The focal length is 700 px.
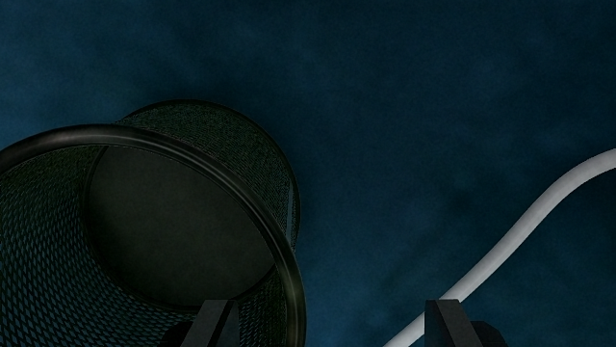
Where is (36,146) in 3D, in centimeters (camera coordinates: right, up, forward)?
(-5.7, 0.6, 14.5)

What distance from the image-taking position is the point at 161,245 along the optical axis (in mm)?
250

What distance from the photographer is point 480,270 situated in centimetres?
21.9

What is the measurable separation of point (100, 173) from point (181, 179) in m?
0.029

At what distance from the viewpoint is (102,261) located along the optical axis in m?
0.251

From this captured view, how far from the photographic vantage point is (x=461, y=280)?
0.728ft

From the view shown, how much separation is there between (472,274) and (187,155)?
113mm

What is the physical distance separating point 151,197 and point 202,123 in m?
0.060

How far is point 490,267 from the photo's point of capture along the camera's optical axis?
0.714 feet

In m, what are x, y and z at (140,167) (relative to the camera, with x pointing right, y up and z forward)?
(-0.059, 0.002, 0.245)

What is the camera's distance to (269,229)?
0.485ft

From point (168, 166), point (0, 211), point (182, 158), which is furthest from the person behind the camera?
point (168, 166)

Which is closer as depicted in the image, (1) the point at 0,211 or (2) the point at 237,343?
(2) the point at 237,343

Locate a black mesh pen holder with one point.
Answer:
(150,173)

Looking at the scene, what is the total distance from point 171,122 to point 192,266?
83 millimetres

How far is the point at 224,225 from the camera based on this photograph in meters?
0.249

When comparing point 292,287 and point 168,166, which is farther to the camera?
point 168,166

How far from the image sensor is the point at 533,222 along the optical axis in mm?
212
